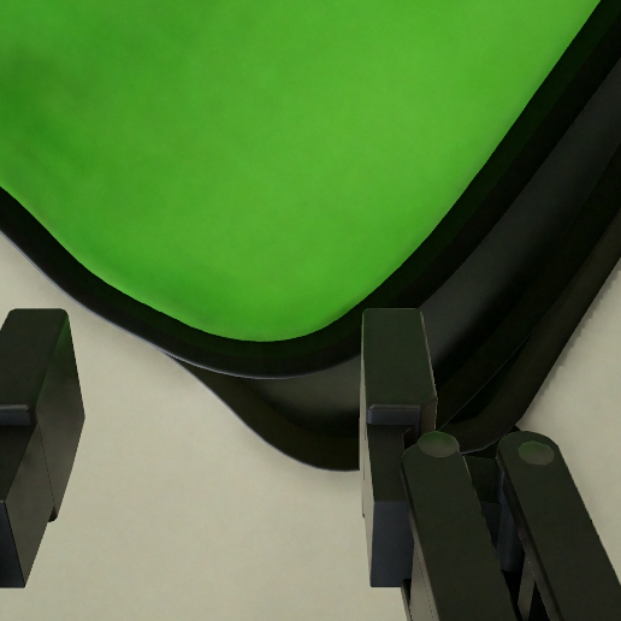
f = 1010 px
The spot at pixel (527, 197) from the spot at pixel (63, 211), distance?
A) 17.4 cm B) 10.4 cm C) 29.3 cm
B)
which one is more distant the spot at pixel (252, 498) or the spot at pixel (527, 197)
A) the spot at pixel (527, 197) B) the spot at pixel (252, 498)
B)
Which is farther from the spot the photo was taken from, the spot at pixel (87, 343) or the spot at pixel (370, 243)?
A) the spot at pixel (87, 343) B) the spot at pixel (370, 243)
A)
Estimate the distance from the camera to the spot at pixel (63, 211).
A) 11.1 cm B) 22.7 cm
B)
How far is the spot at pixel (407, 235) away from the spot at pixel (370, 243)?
0.8 cm
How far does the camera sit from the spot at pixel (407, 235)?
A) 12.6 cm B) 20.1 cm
B)
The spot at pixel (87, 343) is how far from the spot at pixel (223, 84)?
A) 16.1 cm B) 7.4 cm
B)
